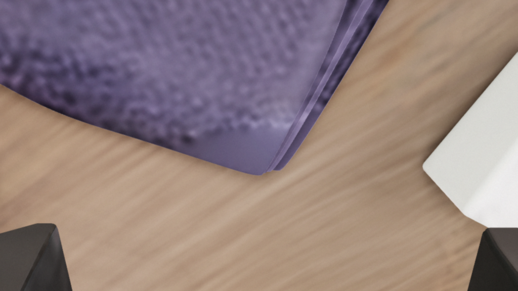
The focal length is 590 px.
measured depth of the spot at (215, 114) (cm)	17.1
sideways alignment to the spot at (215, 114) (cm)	left 1.4
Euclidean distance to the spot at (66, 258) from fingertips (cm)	13.4
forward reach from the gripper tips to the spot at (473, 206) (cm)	6.8
